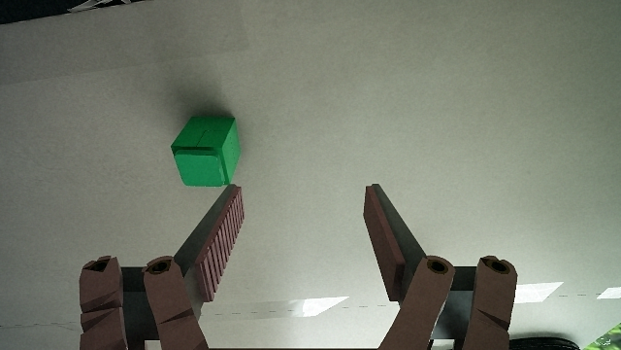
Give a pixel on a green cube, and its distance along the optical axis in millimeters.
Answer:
[213,151], 169 millimeters

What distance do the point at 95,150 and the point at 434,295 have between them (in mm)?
255

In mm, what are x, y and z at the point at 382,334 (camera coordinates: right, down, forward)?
(121, 268, 455)

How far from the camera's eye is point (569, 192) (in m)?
0.244

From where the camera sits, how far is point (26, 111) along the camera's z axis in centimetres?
19.5

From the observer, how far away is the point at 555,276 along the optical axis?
33.5 centimetres

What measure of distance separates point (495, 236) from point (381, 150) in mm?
176

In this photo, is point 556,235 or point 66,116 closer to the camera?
point 66,116

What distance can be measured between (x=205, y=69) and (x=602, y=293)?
541 millimetres

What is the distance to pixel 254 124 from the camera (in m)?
0.201

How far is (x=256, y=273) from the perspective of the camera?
33.3cm

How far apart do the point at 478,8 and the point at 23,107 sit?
30.5cm

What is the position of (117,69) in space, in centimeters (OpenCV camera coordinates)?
(-12.4, -6.8, 17.6)

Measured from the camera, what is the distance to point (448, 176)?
233 millimetres

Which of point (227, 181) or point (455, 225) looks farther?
point (455, 225)

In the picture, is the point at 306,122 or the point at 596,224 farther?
the point at 596,224

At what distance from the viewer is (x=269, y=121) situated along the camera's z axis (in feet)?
0.653

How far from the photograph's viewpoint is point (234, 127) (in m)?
0.195
